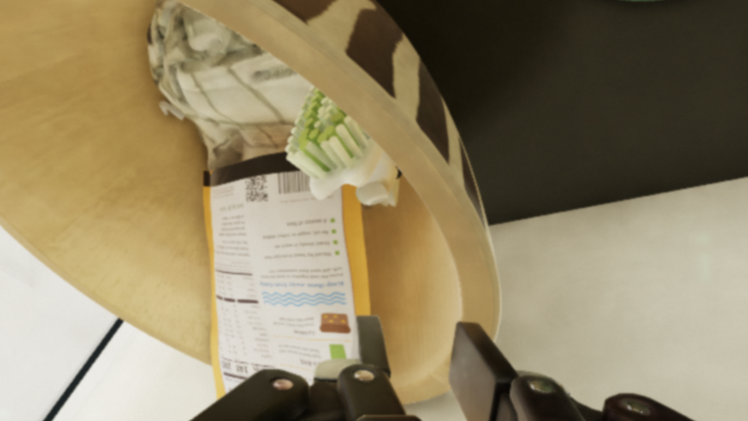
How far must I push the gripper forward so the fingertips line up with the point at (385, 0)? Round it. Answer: 15 cm
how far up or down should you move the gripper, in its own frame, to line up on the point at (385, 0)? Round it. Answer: 13 cm up
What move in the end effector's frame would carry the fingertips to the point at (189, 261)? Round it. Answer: 13 cm to the left, 4 cm down and 23 cm forward
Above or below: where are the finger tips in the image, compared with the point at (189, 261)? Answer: below
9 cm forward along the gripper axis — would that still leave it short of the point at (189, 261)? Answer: yes
